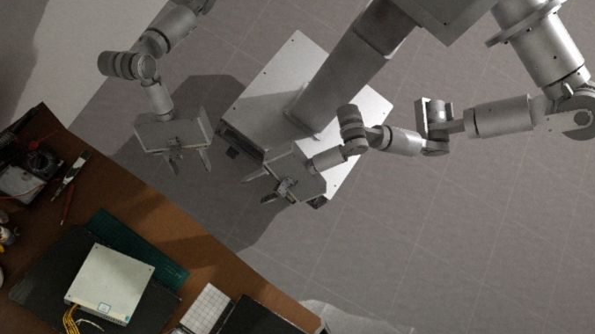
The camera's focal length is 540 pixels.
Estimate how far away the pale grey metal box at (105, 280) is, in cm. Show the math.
Real size ≈ 15.6 cm
Opposite edges: (80, 270), (141, 296)
Size in pixels = √((141 − 80)² + (296 − 270)²) = 66 px
Depth = focal length × real size / size in pixels = 540 × 15.6 / 66 = 127.6 cm
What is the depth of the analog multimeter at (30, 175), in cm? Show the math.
Real size ≈ 10.7 cm
Opposite edges: (14, 160), (45, 189)
Size in pixels = √((45 − 14)² + (189 − 160)²) = 42 px
Depth = focal length × real size / size in pixels = 540 × 10.7 / 42 = 137.6 cm
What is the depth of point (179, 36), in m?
1.274
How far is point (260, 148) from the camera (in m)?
2.045
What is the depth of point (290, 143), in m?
1.318
